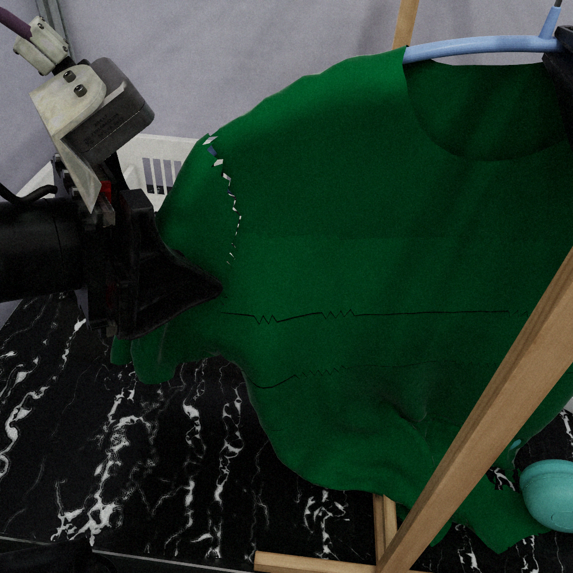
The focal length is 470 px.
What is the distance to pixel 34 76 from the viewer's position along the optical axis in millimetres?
782

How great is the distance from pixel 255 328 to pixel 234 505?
0.27 meters

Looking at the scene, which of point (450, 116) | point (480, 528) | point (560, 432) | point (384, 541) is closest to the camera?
point (450, 116)

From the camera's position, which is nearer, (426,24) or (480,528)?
(480,528)

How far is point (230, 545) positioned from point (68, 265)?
1.266 ft

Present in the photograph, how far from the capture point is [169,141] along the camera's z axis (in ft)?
2.82

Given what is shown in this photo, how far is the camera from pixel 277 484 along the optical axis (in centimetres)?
56.1

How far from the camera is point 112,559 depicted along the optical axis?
19.87 inches

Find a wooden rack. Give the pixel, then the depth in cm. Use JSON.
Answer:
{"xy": [547, 352], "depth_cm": 21.7}

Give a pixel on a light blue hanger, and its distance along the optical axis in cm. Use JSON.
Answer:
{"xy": [492, 45], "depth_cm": 25.8}

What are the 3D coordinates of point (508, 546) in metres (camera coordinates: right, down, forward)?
(0.246, 0.289, 0.522)

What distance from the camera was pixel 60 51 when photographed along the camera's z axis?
23.5 centimetres

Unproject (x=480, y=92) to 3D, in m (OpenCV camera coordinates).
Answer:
(0.119, -0.119, 0.288)

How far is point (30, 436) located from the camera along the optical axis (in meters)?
0.59

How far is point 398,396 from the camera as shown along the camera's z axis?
1.624ft

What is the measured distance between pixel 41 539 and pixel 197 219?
0.42 m

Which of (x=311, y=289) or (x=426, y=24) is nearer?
(x=311, y=289)

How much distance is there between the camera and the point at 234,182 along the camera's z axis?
1.020 ft

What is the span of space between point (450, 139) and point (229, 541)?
0.46 m
